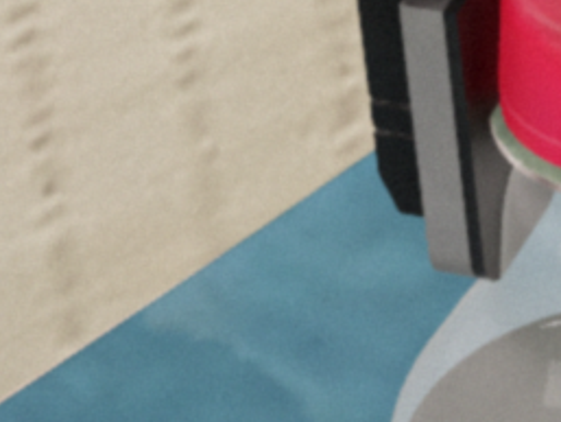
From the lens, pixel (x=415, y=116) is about 1.6 ft away.
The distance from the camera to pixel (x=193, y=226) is 5.6 ft.
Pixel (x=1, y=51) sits 5.3 ft from the camera.
